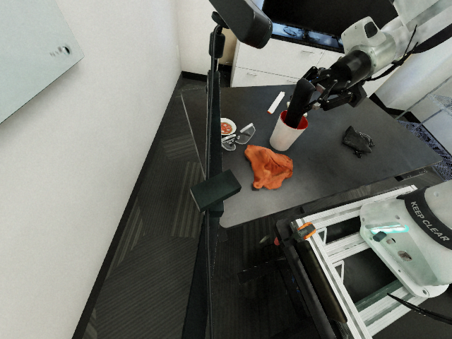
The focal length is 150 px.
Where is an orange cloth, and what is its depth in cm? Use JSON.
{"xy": [268, 162], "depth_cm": 47.7}
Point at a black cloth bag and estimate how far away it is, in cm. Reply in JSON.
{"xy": [354, 137], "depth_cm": 62.0}
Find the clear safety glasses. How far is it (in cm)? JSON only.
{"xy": [246, 131], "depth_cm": 55.2}
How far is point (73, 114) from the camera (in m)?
0.603
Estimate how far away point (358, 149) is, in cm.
59.5
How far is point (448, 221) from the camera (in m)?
0.292
